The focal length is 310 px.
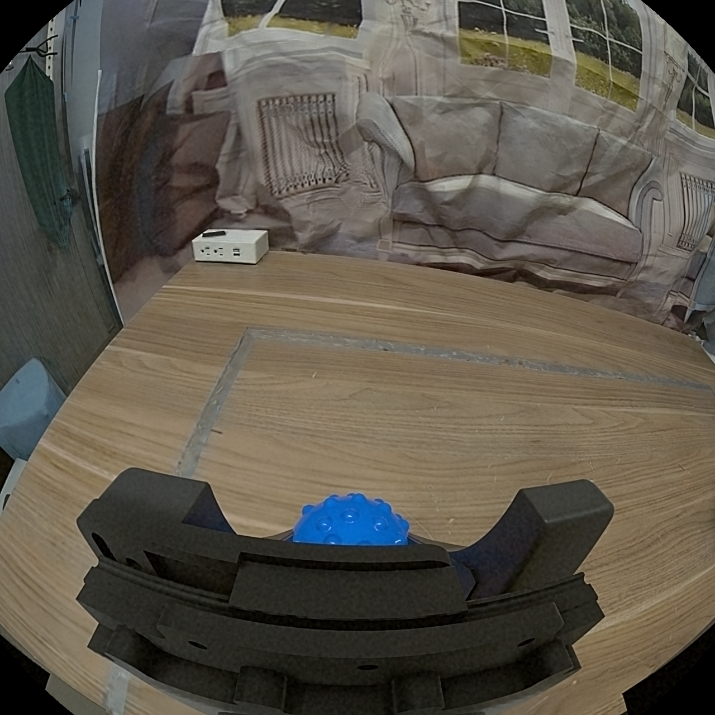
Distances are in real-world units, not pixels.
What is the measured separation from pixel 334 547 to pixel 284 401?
0.301m

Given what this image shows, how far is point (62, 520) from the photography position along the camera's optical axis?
0.178 metres

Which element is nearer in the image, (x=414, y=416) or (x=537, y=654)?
(x=537, y=654)

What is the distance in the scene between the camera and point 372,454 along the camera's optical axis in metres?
0.290

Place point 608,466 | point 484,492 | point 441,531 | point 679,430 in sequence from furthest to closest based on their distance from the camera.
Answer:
point 679,430, point 608,466, point 484,492, point 441,531

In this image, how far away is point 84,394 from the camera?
0.292 meters

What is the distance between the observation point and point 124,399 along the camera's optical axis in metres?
0.299

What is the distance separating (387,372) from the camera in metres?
0.375

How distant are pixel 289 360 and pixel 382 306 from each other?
0.180 m

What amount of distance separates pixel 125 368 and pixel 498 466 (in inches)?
18.10

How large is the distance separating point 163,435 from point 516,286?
67.3cm

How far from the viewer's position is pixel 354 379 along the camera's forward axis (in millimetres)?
361

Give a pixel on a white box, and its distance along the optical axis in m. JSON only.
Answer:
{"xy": [225, 251], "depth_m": 0.537}

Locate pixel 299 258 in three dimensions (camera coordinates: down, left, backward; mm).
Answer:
(-192, 114, -586)

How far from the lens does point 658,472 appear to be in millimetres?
271

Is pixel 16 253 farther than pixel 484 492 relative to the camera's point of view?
Yes

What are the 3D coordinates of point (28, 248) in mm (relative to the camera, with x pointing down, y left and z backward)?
(-529, 1592, -851)

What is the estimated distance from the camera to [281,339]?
1.320ft
